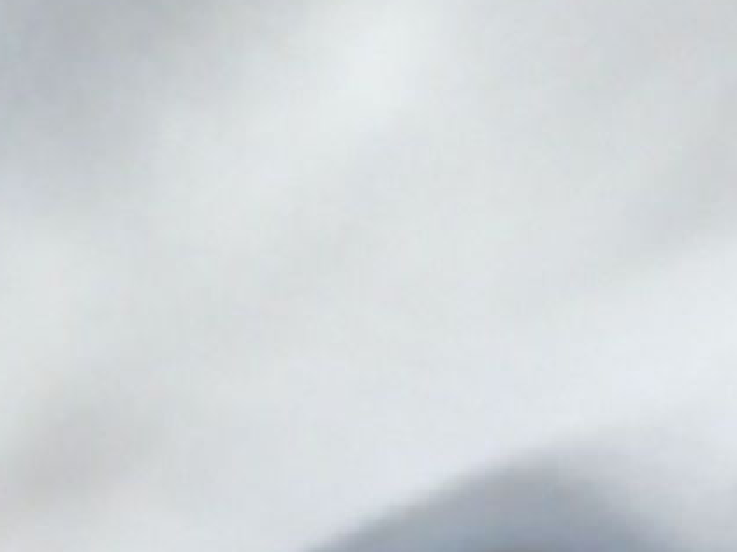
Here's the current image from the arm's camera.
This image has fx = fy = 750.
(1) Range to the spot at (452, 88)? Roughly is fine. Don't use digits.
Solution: thirteen centimetres
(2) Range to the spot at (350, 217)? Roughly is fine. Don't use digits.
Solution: fifteen centimetres
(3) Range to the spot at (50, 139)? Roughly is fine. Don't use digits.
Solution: fourteen centimetres
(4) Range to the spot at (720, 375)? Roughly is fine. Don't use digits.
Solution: seventeen centimetres
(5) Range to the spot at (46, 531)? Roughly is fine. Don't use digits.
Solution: twenty-four centimetres
